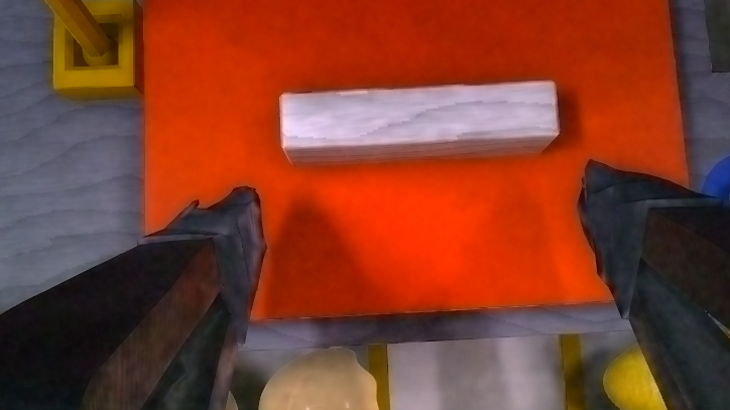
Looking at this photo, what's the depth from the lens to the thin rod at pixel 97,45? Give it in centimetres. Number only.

17.8

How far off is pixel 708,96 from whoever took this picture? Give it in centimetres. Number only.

18.6

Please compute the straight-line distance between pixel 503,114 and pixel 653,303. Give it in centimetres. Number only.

4.7

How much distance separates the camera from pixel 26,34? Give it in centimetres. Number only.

19.1

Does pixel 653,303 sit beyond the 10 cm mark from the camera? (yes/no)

Yes

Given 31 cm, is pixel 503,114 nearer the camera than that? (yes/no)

Yes

